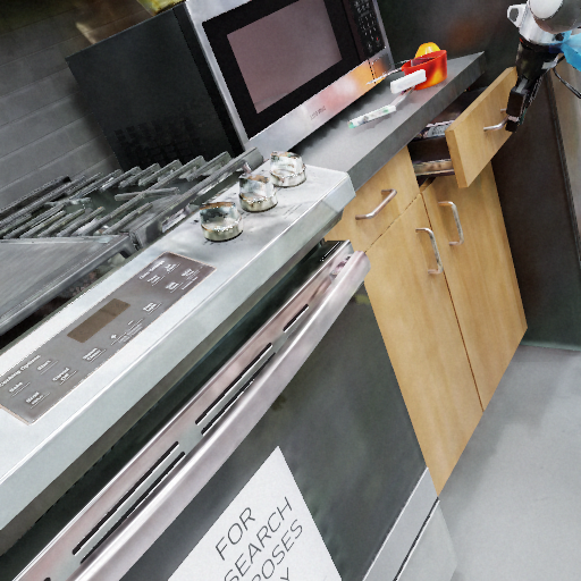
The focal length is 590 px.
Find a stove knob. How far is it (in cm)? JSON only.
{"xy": [254, 198], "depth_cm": 73.3}
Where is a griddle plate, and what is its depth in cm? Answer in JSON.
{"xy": [36, 276], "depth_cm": 70.8}
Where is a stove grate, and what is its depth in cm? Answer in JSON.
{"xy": [226, 169], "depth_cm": 81.3}
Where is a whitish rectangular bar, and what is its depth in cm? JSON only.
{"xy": [410, 82], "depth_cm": 113.1}
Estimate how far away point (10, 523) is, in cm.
49.4
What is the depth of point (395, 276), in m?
1.12
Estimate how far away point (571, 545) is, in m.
1.19
